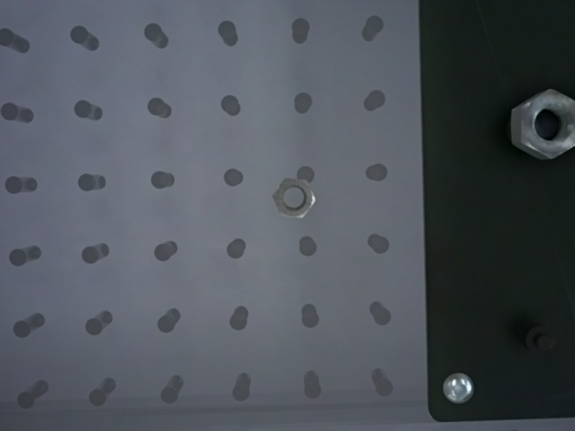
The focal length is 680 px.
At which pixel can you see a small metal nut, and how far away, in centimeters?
[303, 188], 22.7 centimeters

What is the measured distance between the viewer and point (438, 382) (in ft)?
0.77

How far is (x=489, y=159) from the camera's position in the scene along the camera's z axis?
23.0 centimetres

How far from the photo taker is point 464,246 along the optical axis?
0.761 feet

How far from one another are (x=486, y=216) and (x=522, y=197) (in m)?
0.01

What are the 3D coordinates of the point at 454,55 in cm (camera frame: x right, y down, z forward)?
(5.6, -5.4, 22.8)

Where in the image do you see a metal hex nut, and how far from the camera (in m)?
(526, 116), 0.208 m

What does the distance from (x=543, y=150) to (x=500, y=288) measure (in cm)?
5.1

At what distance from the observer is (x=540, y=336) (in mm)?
221

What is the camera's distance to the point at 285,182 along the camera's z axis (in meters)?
0.23

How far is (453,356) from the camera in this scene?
0.768 ft

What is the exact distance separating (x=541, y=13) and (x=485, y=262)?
8.5 centimetres

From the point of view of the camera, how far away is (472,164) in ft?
0.76

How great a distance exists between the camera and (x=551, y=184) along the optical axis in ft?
0.76

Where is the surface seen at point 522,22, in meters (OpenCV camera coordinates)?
(0.079, -0.064, 0.228)

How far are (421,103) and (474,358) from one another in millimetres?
89
